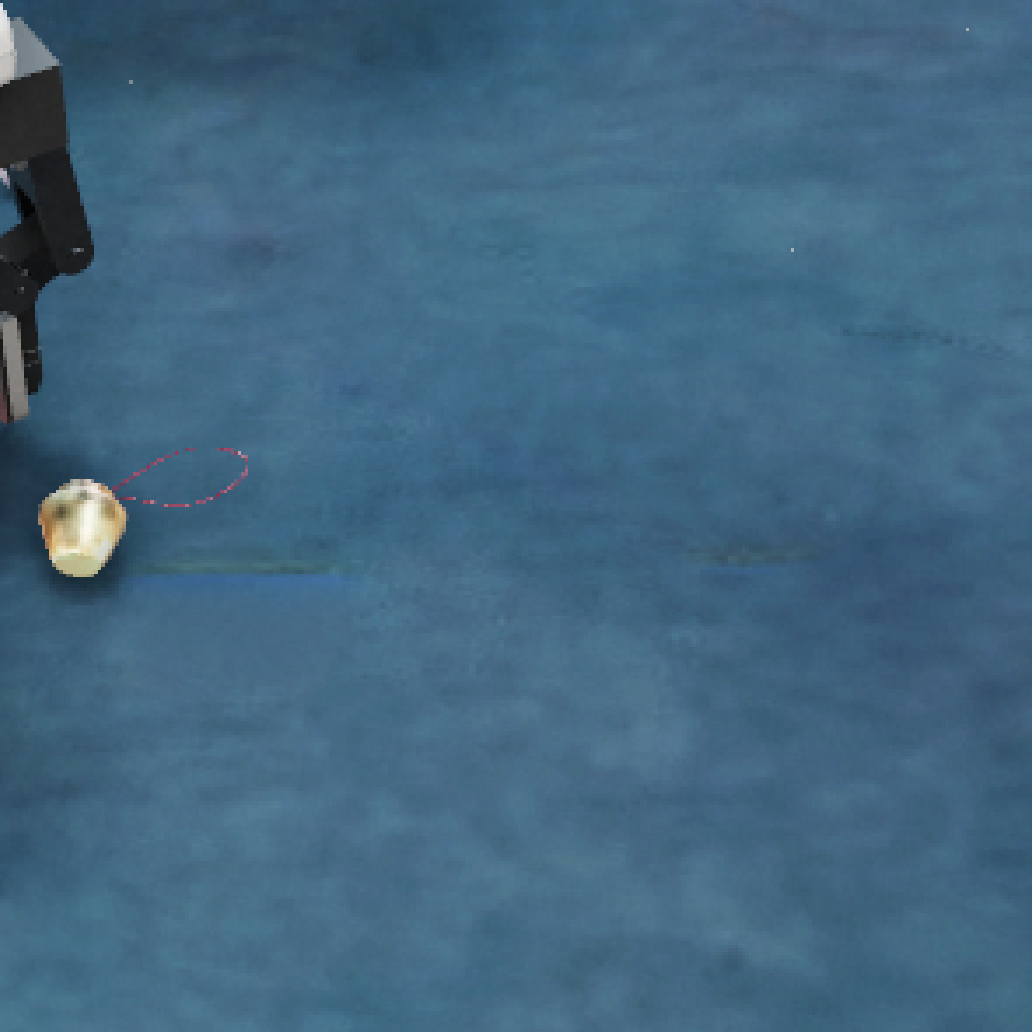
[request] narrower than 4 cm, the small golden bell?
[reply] yes
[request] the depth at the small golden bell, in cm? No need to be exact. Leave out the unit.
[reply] 154
